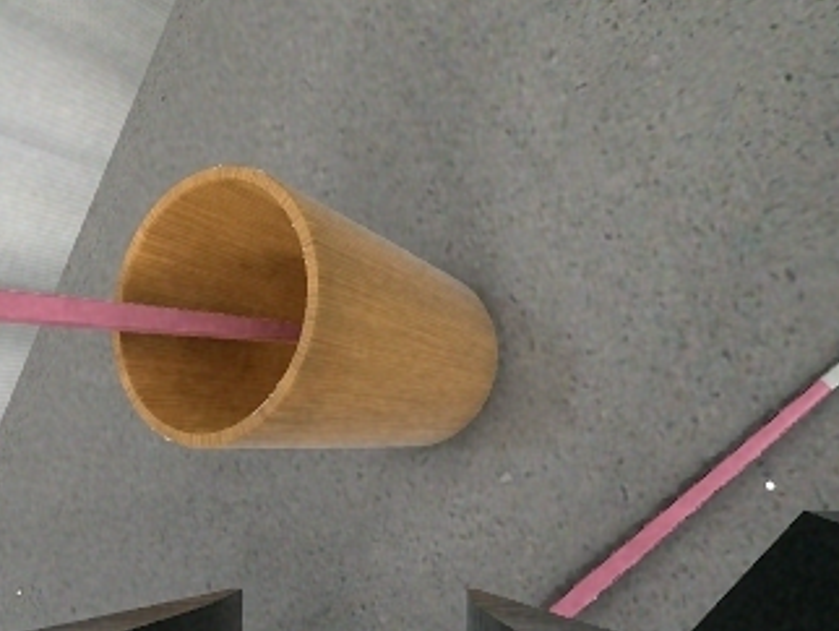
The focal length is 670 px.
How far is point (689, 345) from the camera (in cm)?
25.3
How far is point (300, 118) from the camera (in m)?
0.353
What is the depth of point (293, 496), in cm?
33.7
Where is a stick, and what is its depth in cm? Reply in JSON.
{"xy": [780, 421], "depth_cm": 23.0}
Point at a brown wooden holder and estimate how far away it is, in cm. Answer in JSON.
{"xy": [439, 358], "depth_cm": 23.8}
